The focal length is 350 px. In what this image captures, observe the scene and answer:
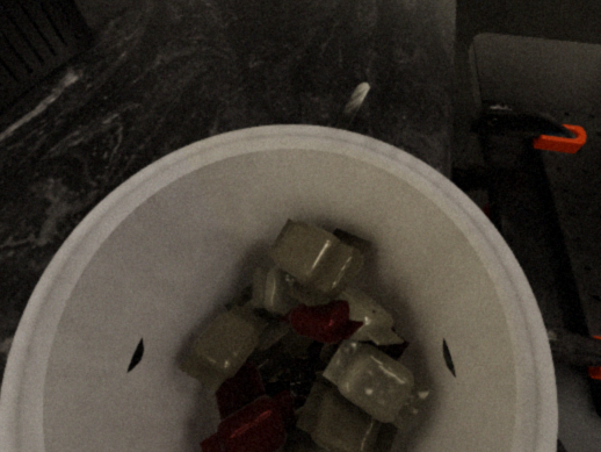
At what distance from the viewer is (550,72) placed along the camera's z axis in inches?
15.97

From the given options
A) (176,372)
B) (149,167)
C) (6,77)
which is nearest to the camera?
(149,167)

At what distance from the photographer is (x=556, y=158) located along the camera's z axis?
320 millimetres

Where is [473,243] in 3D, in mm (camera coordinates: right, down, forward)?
(34, 3, 66)

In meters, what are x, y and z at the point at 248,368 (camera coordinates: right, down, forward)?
(-0.015, 0.043, 0.103)

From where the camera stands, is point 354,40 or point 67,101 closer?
point 67,101

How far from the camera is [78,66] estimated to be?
11.02 inches

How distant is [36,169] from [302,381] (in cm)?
21.2

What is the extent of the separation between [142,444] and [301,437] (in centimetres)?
4.0

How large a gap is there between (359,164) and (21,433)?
0.076 m

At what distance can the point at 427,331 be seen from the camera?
9.1 centimetres

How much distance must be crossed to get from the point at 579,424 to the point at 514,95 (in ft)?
1.086

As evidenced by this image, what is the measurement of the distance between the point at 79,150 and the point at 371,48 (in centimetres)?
23.0

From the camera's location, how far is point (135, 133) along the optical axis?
0.799 feet

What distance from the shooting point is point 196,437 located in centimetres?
10.0

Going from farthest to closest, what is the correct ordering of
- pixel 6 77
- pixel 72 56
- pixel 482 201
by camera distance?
pixel 482 201, pixel 72 56, pixel 6 77

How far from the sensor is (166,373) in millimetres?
97

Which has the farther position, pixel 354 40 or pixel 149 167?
pixel 354 40

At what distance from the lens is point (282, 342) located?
113 millimetres

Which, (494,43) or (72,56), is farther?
(494,43)

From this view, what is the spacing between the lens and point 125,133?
0.800 ft

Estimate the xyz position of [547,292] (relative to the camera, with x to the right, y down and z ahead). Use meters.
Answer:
(0.200, 0.054, 0.267)

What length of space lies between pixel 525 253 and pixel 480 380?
27.1cm
